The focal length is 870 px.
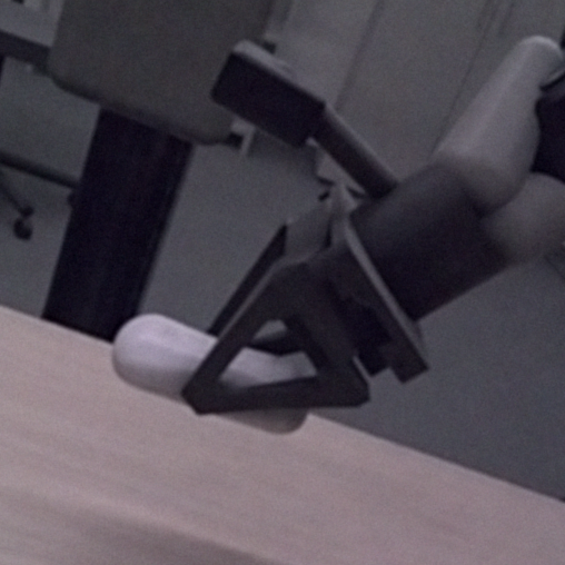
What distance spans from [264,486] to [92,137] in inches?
21.61

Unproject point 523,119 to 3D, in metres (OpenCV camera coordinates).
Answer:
(0.097, -0.065, 0.358)

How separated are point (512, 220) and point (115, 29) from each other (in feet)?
1.675

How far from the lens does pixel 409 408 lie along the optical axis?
7.251 feet

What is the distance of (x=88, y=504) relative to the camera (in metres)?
0.419

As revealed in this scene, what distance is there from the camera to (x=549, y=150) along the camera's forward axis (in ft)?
1.204

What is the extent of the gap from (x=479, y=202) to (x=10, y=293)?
1776 mm

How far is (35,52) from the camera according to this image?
214.3 centimetres

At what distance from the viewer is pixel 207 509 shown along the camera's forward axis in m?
0.450

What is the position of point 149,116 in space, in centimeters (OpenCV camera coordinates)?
(-11.7, -14.6, 79.4)

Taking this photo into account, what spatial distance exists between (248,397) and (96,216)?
627 mm

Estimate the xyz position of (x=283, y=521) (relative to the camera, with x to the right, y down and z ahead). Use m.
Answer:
(0.000, 0.130, 0.465)

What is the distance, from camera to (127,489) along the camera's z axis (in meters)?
0.441

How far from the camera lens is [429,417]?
220.5 cm

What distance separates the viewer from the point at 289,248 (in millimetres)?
363

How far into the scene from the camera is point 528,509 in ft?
1.907

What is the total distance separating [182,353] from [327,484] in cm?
17.6
